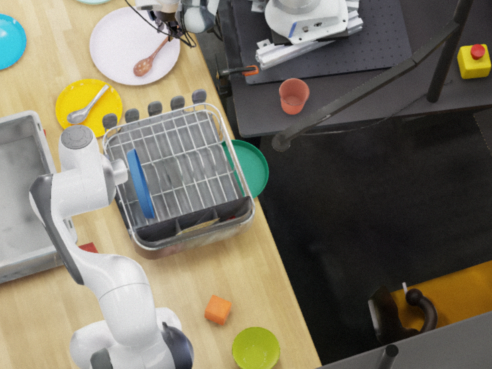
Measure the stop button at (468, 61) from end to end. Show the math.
Actual size ≈ 8.4 cm
Endpoints: (458, 63), (489, 59)
Apparent size = √((489 − 458)² + (63 − 59)²) = 31 px
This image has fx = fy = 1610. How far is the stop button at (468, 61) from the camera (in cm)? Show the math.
Distance = focal length × actual size / apparent size = 1610 × 8.4 / 31 = 436.3 cm
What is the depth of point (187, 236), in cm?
401.6
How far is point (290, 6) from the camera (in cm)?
418.3
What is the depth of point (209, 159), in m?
4.222
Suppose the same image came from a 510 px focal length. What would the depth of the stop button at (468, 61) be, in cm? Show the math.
Distance = focal length × actual size / apparent size = 510 × 8.4 / 31 = 138.2 cm
